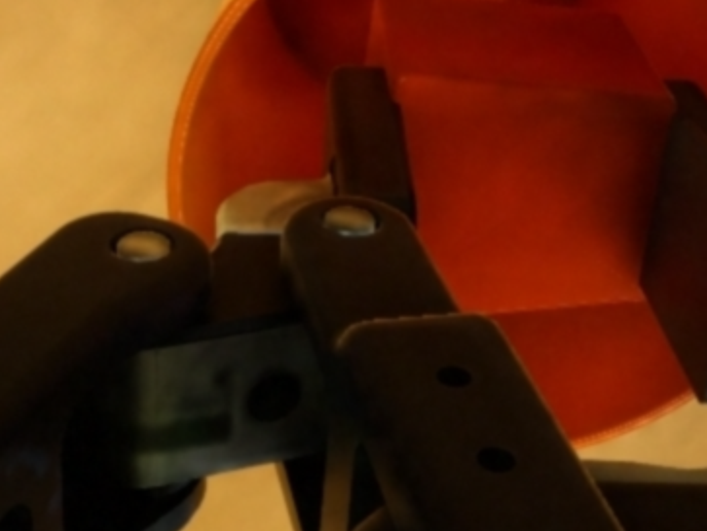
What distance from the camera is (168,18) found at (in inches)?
9.15

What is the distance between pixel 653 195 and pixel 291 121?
0.241ft

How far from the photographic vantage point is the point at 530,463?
0.290 feet

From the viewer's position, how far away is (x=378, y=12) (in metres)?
0.170

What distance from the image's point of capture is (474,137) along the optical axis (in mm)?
155

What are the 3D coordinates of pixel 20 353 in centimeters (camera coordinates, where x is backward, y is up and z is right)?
(-10.1, -0.6, -2.4)

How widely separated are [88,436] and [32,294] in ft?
0.054

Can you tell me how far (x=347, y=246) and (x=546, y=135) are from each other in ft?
0.147

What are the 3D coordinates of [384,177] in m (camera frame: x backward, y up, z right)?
(-0.135, 0.009, 0.003)

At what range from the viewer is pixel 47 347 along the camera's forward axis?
0.335ft

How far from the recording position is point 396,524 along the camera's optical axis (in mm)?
90

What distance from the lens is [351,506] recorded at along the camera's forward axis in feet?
0.338

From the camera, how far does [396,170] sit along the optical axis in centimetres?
13.7

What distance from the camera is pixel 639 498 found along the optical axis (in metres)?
0.096

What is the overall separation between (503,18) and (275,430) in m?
0.070

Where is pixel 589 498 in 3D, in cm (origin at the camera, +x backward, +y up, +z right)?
(-8.6, -1.4, 1.4)
